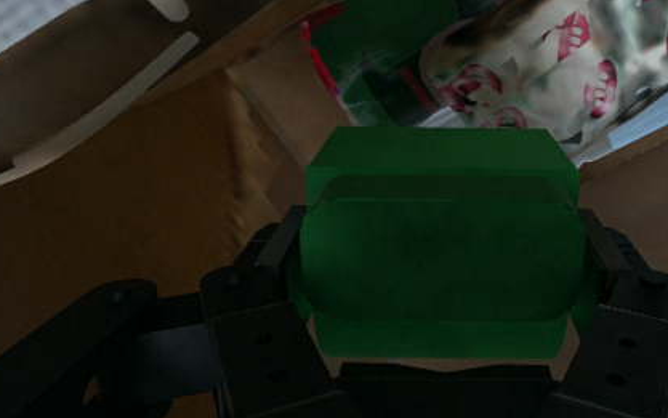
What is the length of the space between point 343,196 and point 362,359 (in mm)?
169

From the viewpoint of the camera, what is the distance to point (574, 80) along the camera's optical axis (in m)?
0.20

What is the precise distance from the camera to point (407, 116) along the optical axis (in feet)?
0.83

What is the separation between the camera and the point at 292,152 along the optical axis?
0.33 metres

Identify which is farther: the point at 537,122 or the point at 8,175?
the point at 537,122

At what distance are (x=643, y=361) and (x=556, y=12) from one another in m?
0.15

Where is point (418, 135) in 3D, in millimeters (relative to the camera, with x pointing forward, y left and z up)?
(160, -23, 20)

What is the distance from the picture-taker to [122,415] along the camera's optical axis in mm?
114

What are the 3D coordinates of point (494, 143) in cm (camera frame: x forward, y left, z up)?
(15.0, -4.2, 1.7)

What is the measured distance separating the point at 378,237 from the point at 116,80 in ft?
0.20

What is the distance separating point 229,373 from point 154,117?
0.18 meters

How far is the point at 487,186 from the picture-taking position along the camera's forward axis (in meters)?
0.12

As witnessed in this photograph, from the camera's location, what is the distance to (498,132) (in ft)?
0.53

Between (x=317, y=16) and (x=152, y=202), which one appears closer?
(x=152, y=202)

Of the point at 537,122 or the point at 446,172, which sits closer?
the point at 446,172

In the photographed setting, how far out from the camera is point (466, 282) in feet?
0.40

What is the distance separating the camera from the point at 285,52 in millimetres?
310
